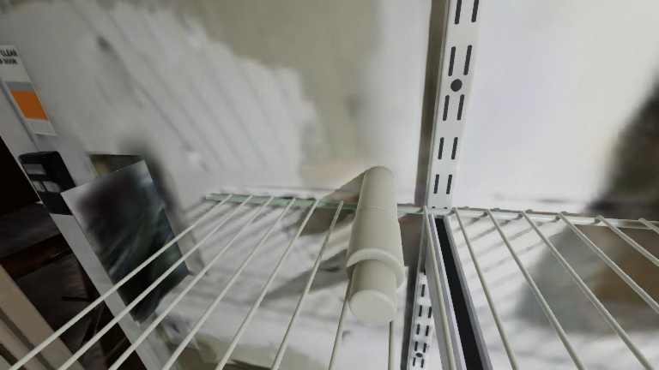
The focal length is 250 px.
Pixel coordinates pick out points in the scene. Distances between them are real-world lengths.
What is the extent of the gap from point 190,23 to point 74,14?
135 millimetres

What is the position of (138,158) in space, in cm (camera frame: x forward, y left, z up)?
(34.4, 26.4, 3.7)

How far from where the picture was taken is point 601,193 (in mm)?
204

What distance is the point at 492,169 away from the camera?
0.712 feet

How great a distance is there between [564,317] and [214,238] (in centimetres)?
41.8

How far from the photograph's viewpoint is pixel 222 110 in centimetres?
25.7

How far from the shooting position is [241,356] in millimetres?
464

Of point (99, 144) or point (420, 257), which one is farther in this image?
point (99, 144)

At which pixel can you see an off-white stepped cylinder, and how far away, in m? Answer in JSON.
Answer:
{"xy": [373, 232], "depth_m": 0.141}

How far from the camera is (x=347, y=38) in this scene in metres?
0.20

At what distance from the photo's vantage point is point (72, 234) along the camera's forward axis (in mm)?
418

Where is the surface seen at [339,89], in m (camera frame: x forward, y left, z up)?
(0.220, -0.009, 0.085)

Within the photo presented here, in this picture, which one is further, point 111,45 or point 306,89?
point 111,45

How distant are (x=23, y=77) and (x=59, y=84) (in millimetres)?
54

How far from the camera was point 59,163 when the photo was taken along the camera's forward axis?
34.8 centimetres

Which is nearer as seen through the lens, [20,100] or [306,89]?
[306,89]

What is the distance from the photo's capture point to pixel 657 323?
0.24m

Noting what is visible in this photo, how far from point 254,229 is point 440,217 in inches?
8.61
